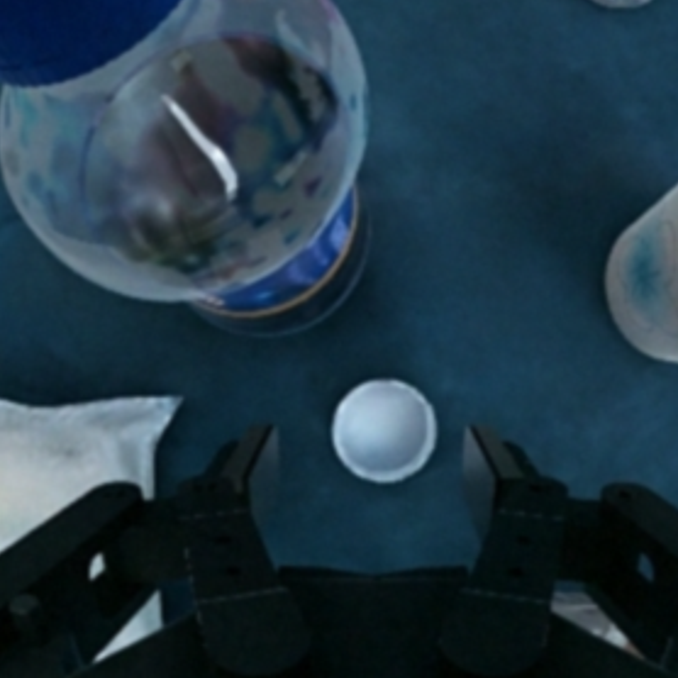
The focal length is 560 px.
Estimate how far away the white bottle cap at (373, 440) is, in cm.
17.9
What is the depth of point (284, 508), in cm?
17.7
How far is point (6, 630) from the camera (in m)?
0.06
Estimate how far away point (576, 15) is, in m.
0.19
